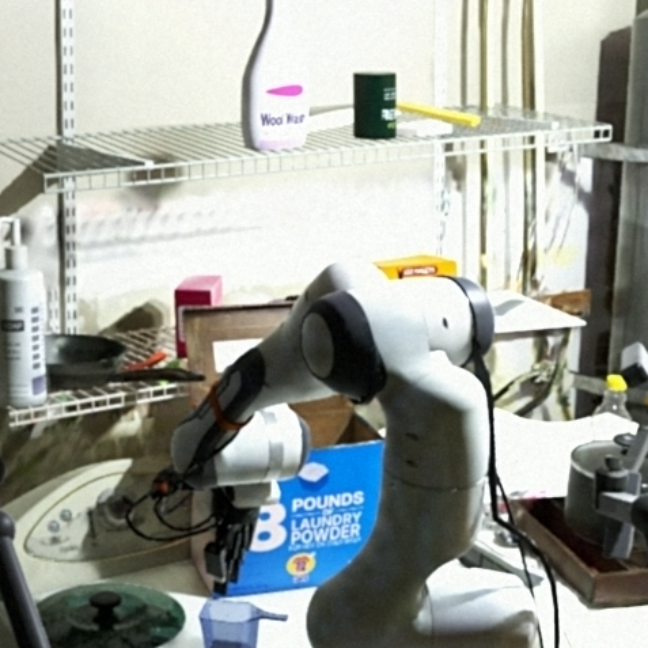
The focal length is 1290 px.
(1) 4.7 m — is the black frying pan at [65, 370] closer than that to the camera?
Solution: Yes
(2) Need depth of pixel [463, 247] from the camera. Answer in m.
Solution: About 2.93 m
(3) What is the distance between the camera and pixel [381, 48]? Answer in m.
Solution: About 2.68 m
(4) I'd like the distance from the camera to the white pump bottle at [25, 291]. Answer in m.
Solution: About 1.96 m
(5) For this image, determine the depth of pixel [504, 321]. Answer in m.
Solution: About 2.54 m
